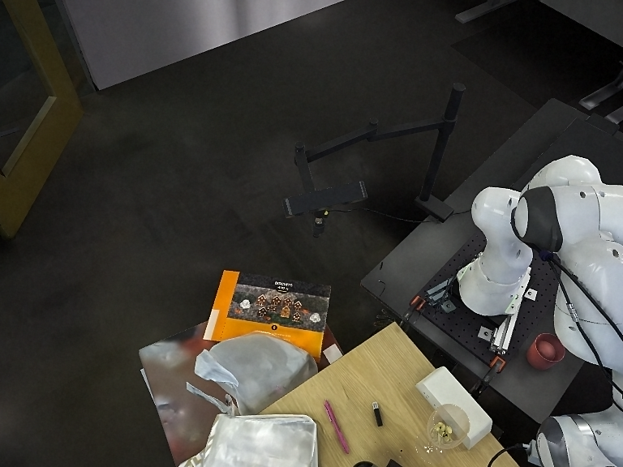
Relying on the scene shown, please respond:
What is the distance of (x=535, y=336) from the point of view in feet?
4.769

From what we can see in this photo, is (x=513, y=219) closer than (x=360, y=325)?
Yes

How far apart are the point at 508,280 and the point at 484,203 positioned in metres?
0.249

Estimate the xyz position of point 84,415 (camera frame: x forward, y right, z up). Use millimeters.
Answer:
(2011, -878, -705)

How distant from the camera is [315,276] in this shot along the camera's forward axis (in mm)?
2401

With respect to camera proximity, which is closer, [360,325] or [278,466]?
[278,466]

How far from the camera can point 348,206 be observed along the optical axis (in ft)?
8.695

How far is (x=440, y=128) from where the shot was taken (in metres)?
1.451

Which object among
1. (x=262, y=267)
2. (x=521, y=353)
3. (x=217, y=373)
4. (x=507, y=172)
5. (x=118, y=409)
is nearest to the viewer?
(x=217, y=373)

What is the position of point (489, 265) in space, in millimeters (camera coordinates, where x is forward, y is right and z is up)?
(1290, 442, -80)

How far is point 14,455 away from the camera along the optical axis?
192.1 cm

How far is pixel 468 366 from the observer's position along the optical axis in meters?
1.396

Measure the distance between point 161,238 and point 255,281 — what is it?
0.999 metres

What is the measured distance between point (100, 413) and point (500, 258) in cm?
162.1

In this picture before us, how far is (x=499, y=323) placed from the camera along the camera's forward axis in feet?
4.585

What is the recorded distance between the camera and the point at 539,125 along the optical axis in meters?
1.976

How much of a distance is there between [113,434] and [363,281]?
117.8cm
